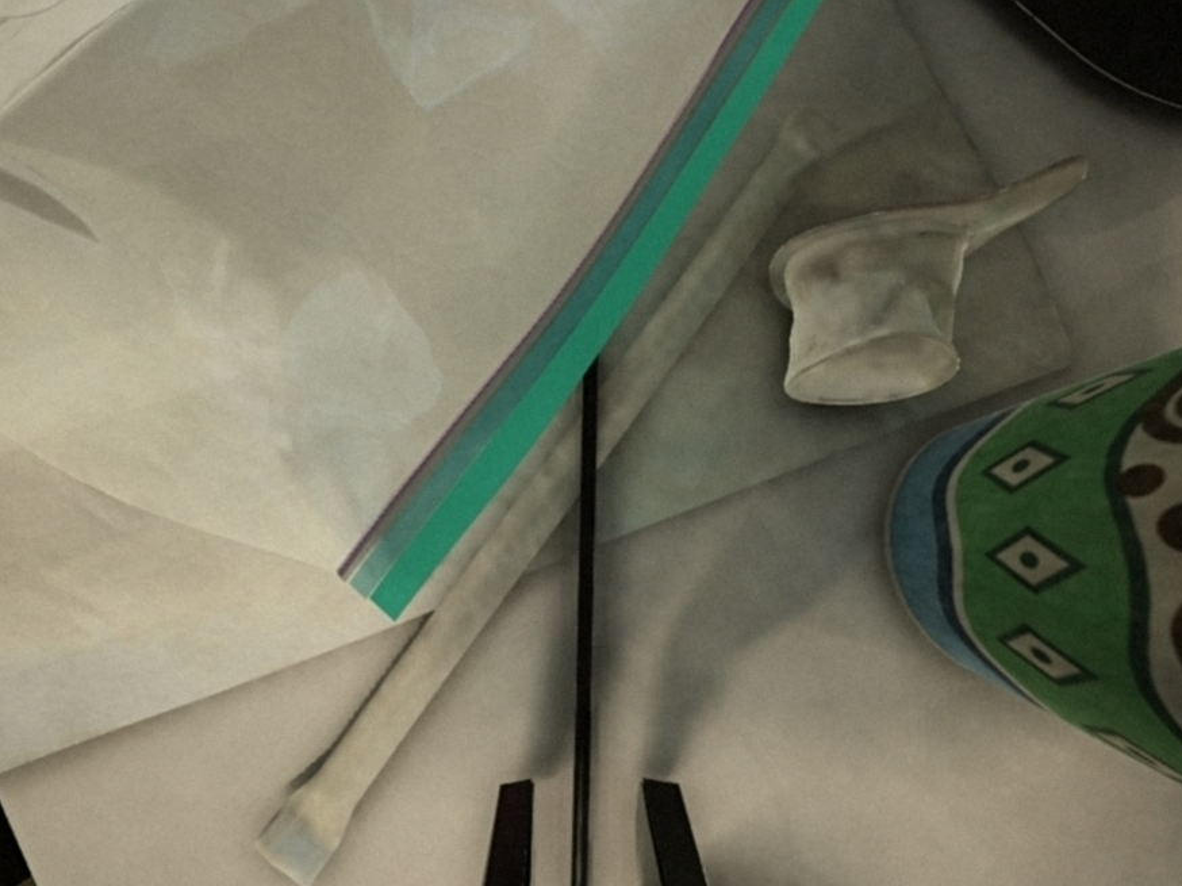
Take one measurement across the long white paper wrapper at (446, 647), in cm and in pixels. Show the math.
Real span ~ 9.8 cm
Edge pixels: (278, 868), (580, 472)
Span in pixels = sqrt((580 - 278)**2 + (868 - 472)**2) = 498 px
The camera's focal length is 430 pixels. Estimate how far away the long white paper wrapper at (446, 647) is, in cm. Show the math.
Distance = focal length * real span / span in pixels = 430 * 9.8 / 498 = 8.5 cm
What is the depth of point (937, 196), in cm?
10.5
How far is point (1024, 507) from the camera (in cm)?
6.5
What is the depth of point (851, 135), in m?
0.108
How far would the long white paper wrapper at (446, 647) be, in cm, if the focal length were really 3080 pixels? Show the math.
Distance = focal length * real span / span in pixels = 3080 * 9.8 / 498 = 60.6 cm
